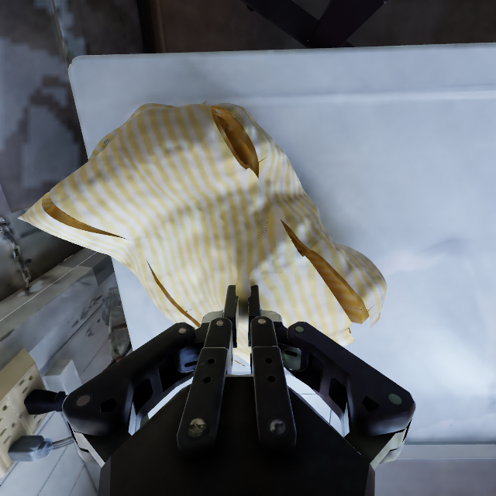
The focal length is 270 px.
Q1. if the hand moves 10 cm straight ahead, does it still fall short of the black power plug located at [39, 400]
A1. no

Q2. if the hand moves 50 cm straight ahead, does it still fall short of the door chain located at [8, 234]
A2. no

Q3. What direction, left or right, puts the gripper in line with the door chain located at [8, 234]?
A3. left

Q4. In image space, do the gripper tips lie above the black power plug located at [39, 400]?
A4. yes

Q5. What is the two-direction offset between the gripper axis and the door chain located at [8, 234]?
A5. left 35.3 cm / down 3.1 cm

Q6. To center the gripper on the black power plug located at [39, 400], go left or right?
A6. left

